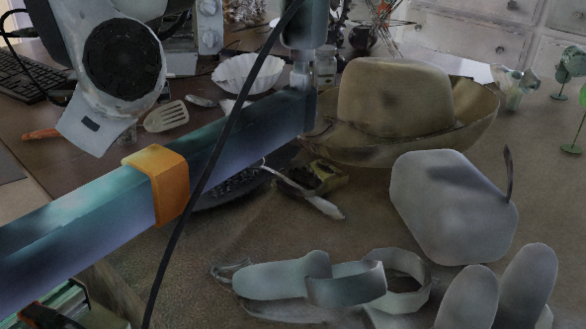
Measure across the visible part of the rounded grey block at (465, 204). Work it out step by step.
Actual span ≈ 13.1 cm
Edges: (398, 212), (510, 200)
Span in pixels = √((510 − 398)² + (212 − 200)²) = 113 px
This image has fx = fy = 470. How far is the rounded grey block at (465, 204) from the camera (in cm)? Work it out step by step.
Depth = focal length × actual span ÷ span in pixels = 470 × 13.1 ÷ 113 = 54.5 cm
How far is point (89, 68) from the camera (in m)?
0.401
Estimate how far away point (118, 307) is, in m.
0.596
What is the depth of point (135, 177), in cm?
20.9
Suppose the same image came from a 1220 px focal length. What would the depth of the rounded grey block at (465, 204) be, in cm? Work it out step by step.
Depth = focal length × actual span ÷ span in pixels = 1220 × 13.1 ÷ 113 = 141.4 cm
